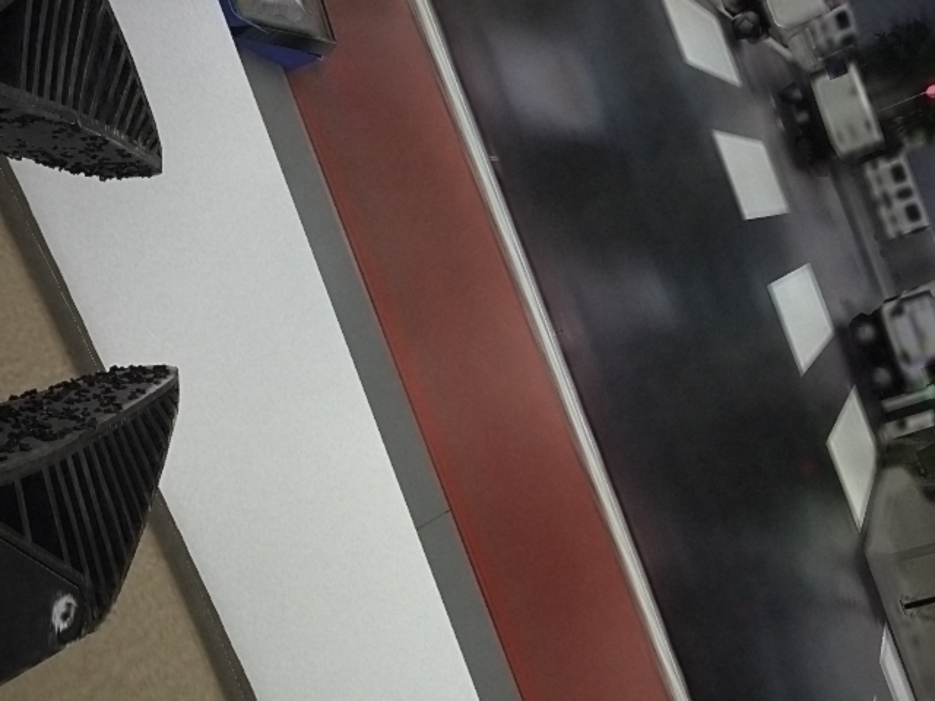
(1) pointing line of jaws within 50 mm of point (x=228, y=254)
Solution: No
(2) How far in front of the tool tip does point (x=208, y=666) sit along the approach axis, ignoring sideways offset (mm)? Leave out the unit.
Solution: 200
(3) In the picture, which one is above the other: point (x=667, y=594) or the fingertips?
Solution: The fingertips
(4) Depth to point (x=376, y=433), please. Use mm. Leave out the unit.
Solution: 586
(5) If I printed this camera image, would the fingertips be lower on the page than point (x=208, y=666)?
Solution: No
